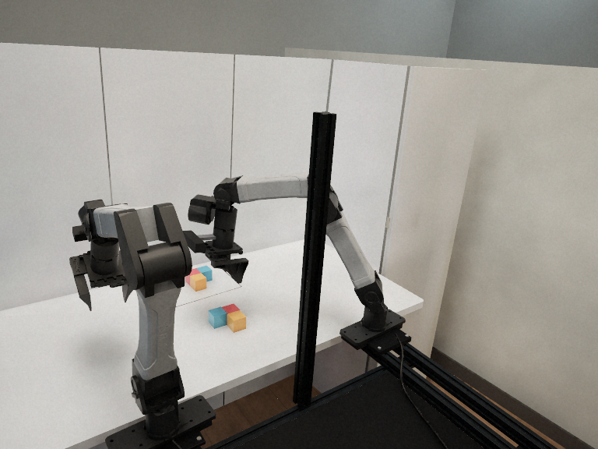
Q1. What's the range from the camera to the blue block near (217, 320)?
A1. 1.25 metres

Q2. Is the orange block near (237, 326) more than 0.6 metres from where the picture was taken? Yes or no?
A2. yes

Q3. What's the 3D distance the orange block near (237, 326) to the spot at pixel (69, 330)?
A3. 0.45 metres

